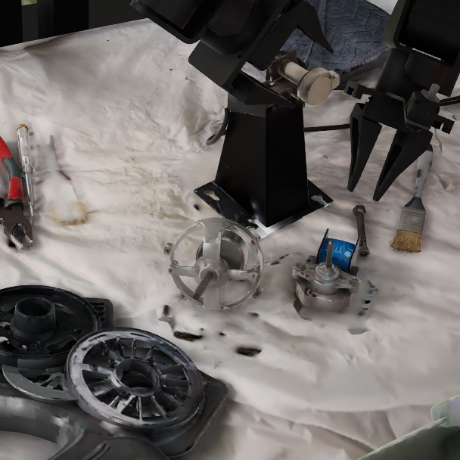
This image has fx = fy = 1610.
Prompt: How wide must the gripper open to fit around the silver rotor?
A. 0.16 metres
B. 0.30 metres
C. 0.09 metres
D. 0.55 metres
Response: C

Prompt: Check which of the clear tester screwdriver and the round motor cover seen at column 181, row 403 is farther from the camera.
A. the clear tester screwdriver
B. the round motor cover
Response: A

Prompt: If I'm looking through this camera, how far away is the silver rotor?
A. 2.56 metres
B. 1.50 metres
Response: B

Prompt: Distance from the round motor cover seen at column 181, row 403 to the clear tester screwdriver seen at column 30, row 170?
A. 1.43 metres
B. 0.71 metres
C. 0.35 metres
Response: C

Prompt: Depth of the small blue coil motor seen at column 318, row 290 from the viewer?
A. 1.49 metres
B. 0.75 metres
C. 0.38 metres
D. 2.98 metres
Response: A

